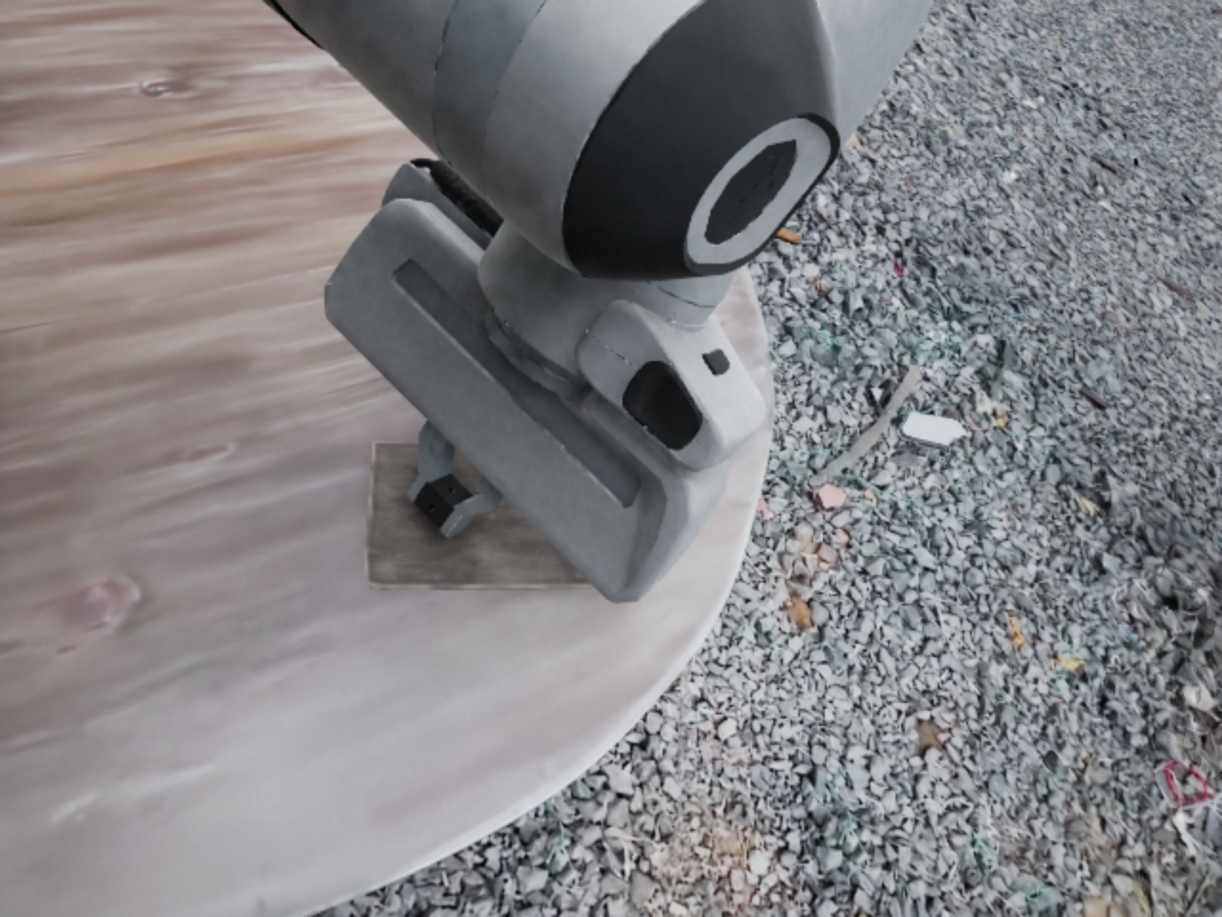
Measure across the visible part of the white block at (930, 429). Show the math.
True span ≈ 8.4 cm
Edge pixels: (903, 423), (963, 437)
Span in pixels = √((963 - 903)² + (437 - 423)²) = 62 px
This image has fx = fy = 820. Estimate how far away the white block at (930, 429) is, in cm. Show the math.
Depth = focal length × true span / span in pixels = 820 × 8.4 / 62 = 111.1 cm
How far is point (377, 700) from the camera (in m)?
0.360
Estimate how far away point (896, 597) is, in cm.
105.8
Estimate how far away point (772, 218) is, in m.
0.238
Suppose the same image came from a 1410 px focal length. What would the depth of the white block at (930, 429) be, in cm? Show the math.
Depth = focal length × true span / span in pixels = 1410 × 8.4 / 62 = 191.0 cm
